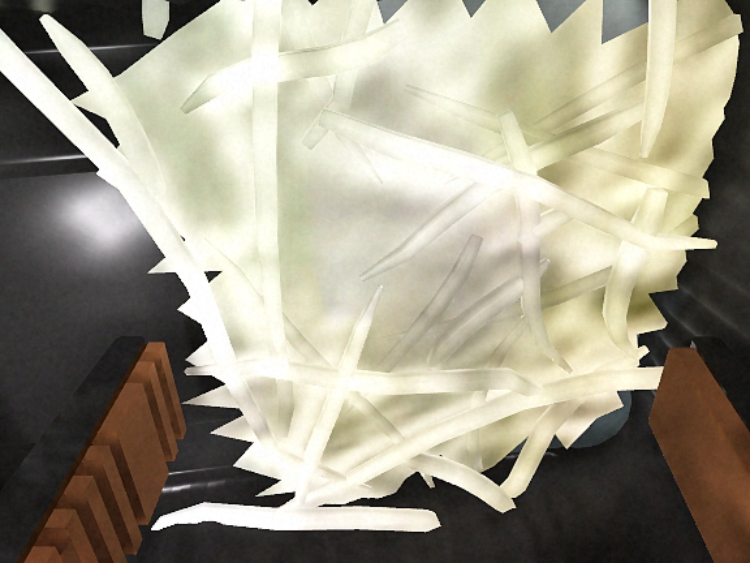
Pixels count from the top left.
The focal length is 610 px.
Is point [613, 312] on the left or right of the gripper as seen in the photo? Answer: right
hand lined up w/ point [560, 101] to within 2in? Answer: Yes
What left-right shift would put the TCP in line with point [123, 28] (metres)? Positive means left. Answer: 0.034
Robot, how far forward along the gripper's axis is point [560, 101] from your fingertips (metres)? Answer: 0.010
